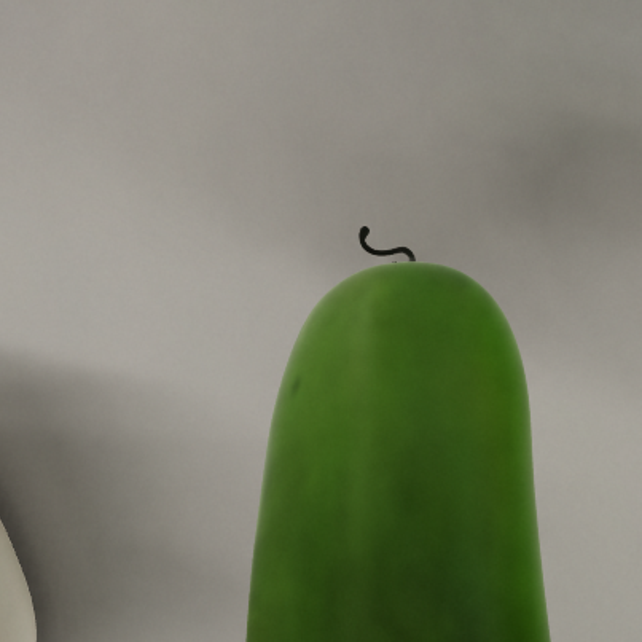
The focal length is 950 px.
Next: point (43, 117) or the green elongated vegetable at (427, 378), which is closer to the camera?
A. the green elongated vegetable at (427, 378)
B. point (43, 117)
A. the green elongated vegetable at (427, 378)
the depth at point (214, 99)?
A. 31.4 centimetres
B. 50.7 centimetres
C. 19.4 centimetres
A. 31.4 centimetres
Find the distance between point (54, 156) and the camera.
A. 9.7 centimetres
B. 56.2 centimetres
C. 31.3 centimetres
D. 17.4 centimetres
C. 31.3 centimetres
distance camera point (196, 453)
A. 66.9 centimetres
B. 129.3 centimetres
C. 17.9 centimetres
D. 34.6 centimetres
D. 34.6 centimetres
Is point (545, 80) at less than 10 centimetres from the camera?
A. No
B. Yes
A. No
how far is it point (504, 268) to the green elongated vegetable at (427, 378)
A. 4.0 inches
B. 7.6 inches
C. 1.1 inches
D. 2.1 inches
B. 7.6 inches
